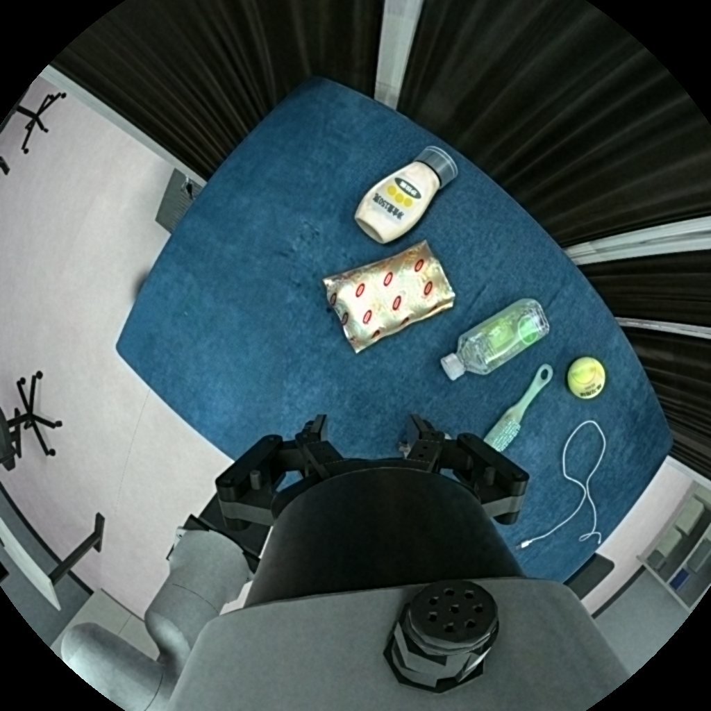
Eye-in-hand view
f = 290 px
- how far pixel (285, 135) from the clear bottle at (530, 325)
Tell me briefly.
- Around 441 millimetres.
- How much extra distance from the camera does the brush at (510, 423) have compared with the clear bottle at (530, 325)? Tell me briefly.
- My estimate is 56 millimetres.
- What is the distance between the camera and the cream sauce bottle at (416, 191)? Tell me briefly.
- That's 312 millimetres.
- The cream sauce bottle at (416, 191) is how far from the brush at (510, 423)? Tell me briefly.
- Close to 347 millimetres.
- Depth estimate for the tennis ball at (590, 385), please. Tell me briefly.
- 333 millimetres, roughly.
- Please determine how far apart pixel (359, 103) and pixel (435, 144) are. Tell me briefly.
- Close to 137 millimetres.
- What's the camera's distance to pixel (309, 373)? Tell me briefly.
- The depth is 394 millimetres.
